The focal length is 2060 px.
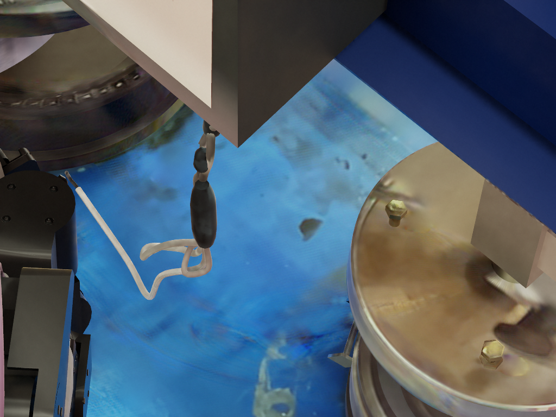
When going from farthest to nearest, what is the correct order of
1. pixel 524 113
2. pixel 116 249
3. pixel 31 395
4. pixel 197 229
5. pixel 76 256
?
pixel 116 249, pixel 197 229, pixel 76 256, pixel 524 113, pixel 31 395

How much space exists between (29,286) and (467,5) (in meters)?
0.272

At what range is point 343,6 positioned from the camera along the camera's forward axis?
43.09 inches

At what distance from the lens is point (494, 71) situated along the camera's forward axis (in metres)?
1.103

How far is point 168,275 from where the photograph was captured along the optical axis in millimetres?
1441

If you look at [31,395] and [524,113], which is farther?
[524,113]

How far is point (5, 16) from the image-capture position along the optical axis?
4.774 ft

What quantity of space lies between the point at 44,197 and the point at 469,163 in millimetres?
304

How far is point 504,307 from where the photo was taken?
1.347 m

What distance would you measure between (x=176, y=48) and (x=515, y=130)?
0.188m

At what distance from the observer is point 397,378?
1.339 meters

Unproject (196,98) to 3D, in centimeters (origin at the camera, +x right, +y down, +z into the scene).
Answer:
(-4.3, -5.9, 109.7)

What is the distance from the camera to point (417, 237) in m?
1.371

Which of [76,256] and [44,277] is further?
[76,256]

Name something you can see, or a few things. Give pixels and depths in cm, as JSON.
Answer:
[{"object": "white cable", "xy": [130, 266], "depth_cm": 152.0}]

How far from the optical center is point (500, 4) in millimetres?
1062

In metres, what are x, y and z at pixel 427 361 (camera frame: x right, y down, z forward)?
(0.096, 0.098, 1.320)

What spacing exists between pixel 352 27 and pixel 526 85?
102mm
